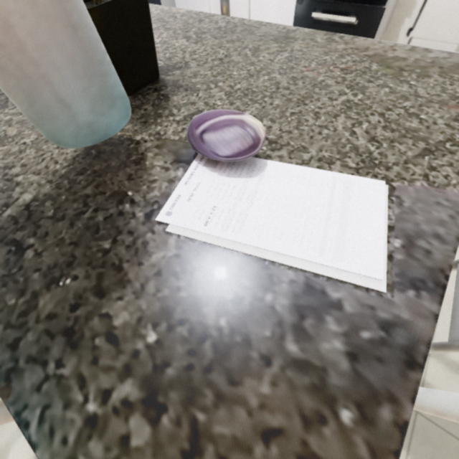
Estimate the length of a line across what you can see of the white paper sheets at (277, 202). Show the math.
Physical span ≈ 21.9 cm
Edge pixels: (182, 177), (384, 231)
Span in the image = √((384 − 182)² + (231 − 177)²) = 209 px
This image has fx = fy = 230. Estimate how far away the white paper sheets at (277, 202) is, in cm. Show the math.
Distance from the camera = focal length × physical span ÷ span in the image = 230 × 21.9 ÷ 209 = 24.1 cm
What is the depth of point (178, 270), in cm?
21.2
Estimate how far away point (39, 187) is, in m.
0.283
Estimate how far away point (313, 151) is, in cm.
28.6
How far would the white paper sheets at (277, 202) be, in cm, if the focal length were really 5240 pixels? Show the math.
Distance from the camera = focal length × physical span ÷ span in the image = 5240 × 21.9 ÷ 209 = 549.1 cm
